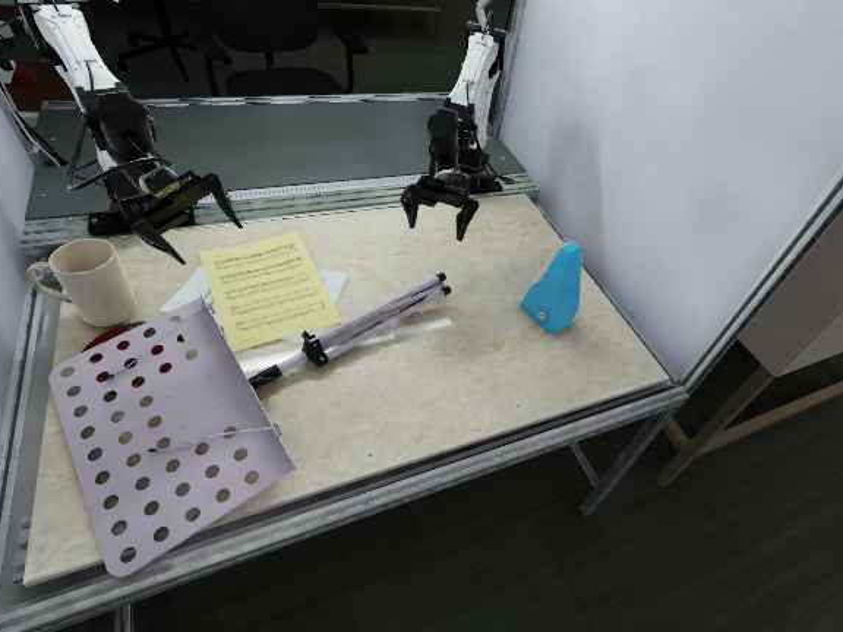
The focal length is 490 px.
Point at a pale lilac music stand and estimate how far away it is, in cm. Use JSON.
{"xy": [201, 414], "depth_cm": 78.5}
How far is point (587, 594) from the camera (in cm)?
145.7
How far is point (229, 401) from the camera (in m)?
0.800
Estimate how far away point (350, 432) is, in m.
0.857
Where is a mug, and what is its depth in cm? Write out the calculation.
Pixel: (98, 272)
Opposite edges: (64, 245), (97, 326)
Apparent size = sqrt((97 - 64)**2 + (326 - 245)**2) = 87 px
Actual size ~ 14.9 cm
Distance = focal length * actual size / apparent size = 490 * 14.9 / 87 = 83.9 cm
